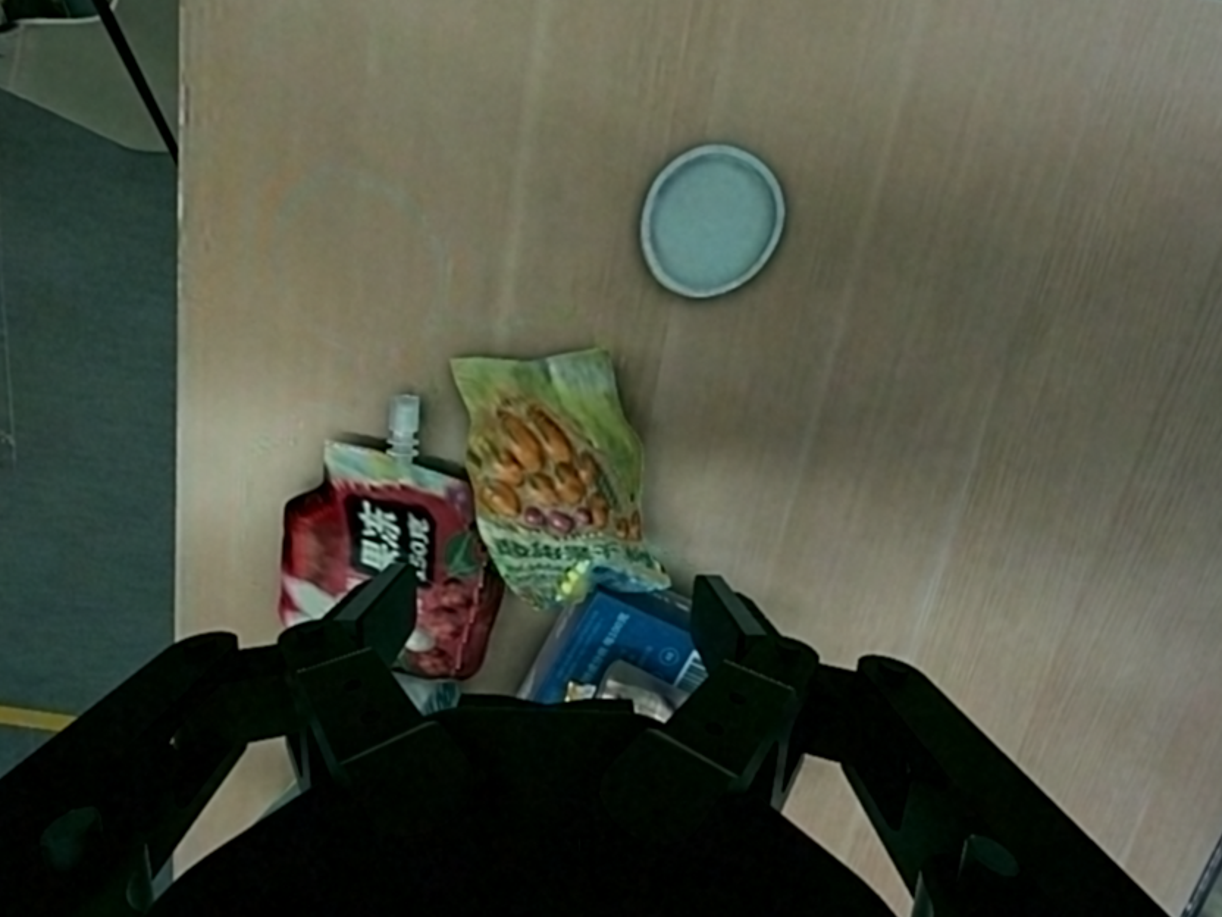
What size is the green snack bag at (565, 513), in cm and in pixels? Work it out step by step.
Real size ≈ 12.8 cm
Opposite edges: (535, 360), (583, 599)
Apparent size = √((583 - 535)² + (599 - 360)²) = 244 px
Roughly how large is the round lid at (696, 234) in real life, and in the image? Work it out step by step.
Real size ≈ 7.4 cm
Opposite edges: (655, 276), (765, 166)
Apparent size = √((765 - 655)² + (276 - 166)²) = 156 px
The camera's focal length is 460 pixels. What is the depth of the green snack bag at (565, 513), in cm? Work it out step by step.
Depth = focal length × real size / apparent size = 460 × 12.8 / 244 = 24.1 cm
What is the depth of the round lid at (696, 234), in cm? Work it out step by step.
Depth = focal length × real size / apparent size = 460 × 7.4 / 156 = 21.8 cm
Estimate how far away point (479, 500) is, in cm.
23.6
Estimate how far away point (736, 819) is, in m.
0.060
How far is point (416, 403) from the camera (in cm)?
24.4
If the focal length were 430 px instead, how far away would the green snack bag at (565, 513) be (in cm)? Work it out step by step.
Depth = focal length × real size / apparent size = 430 × 12.8 / 244 = 22.6 cm
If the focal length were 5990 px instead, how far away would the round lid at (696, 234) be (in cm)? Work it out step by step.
Depth = focal length × real size / apparent size = 5990 × 7.4 / 156 = 284.1 cm
